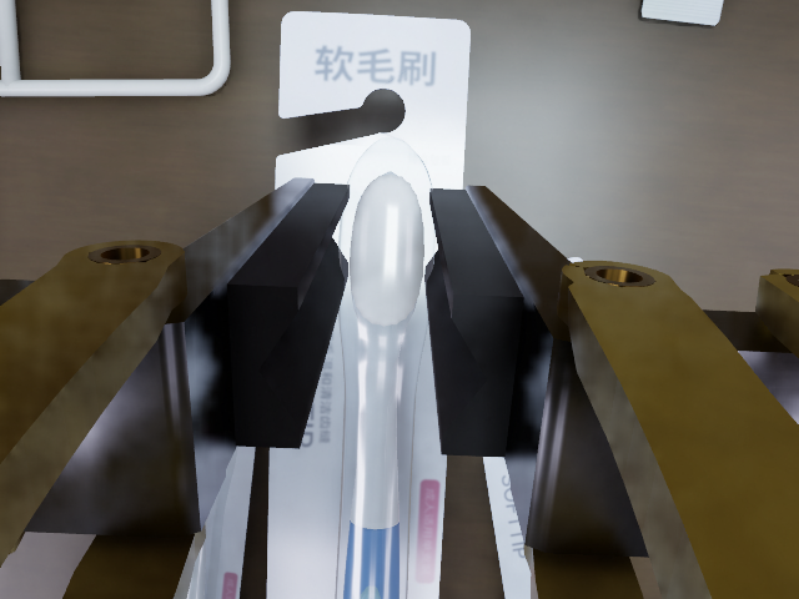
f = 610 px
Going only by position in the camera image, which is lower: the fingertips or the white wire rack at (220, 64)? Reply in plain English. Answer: In the camera image, the fingertips appear lower than the white wire rack at (220, 64).
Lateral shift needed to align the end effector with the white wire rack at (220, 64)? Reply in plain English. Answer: Maybe 0.051 metres left.
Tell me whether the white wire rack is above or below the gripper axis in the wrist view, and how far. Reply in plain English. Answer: Estimate: 0.035 metres up.
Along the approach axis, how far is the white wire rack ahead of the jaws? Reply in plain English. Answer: 0.068 metres forward.
